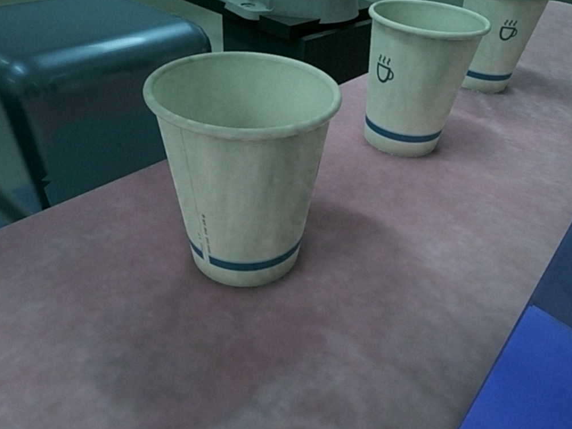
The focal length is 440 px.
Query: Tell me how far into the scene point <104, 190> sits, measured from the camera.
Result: 25.3 centimeters
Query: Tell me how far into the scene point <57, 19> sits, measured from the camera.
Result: 41.8 centimeters
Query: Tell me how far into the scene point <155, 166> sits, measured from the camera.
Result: 27.5 centimeters
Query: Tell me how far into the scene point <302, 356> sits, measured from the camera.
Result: 17.4 centimeters
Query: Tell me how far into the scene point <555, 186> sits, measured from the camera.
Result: 28.4 centimeters
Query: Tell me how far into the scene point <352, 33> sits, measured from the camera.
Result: 54.5 centimeters
